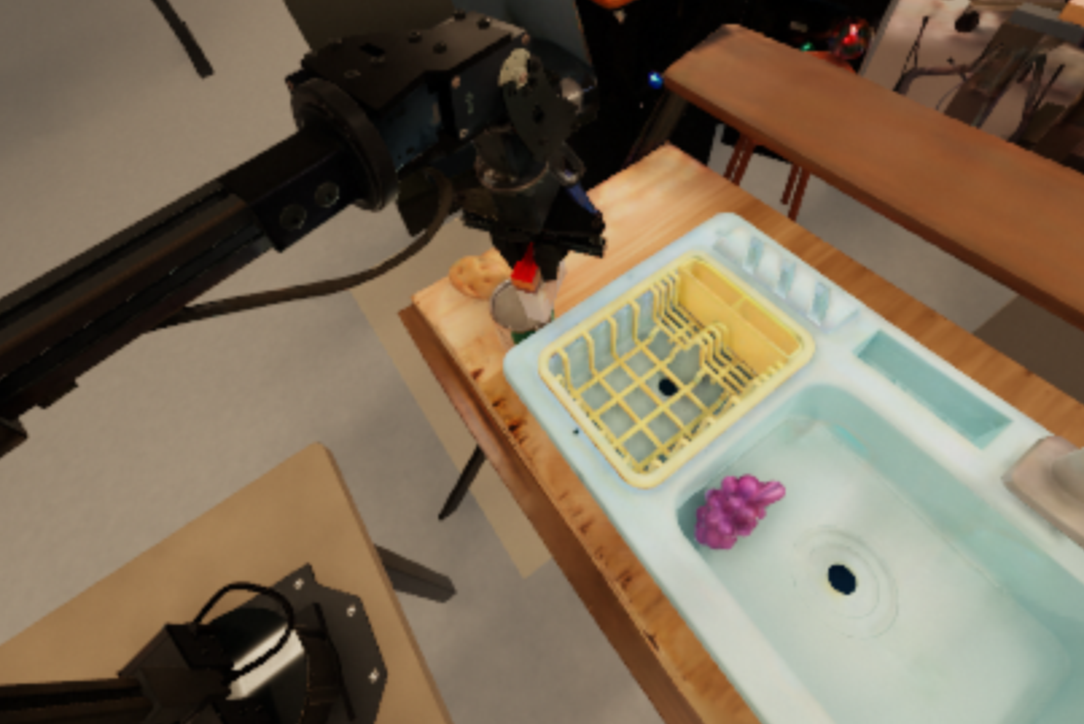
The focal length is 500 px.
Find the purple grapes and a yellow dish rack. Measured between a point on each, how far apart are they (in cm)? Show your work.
Purple grapes: pixel (738, 507), depth ≈ 34.3 cm
Yellow dish rack: pixel (765, 327), depth ≈ 39.8 cm
Difference in the image plane ≈ 12.9 cm
Depth difference = 39.8 - 34.3 = 5.5 cm
Total distance = sqrt(difference in the image plane^2 + depth difference^2) = sqrt(12.9^2 + 5.5^2) = 14.0 cm
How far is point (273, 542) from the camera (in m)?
0.452
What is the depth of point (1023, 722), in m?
0.291
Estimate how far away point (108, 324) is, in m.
0.142
